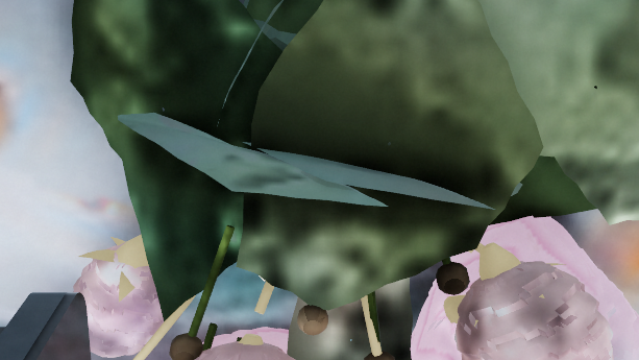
Find which of the spot at (623, 281) and the spot at (234, 46) lies farther from the camera.

The spot at (623, 281).

Find the real distance, not the image one, between the spot at (113, 63) and the spot at (234, 46).

Approximately 26 mm.

Give me the depth of the spot at (445, 80).

Approximately 158 mm.

How far is the spot at (193, 128) located from the spot at (562, 21)?

Approximately 72 mm.

Depth estimate for the spot at (562, 21), please.

Approximately 166 mm.

what is distance between the spot at (445, 80) and the spot at (83, 45)

Approximately 72 mm.

What's the camera depth reading for the spot at (113, 63)?

Approximately 173 mm.

Checking: how far is the spot at (83, 45) from my camera right now?

Approximately 176 mm.

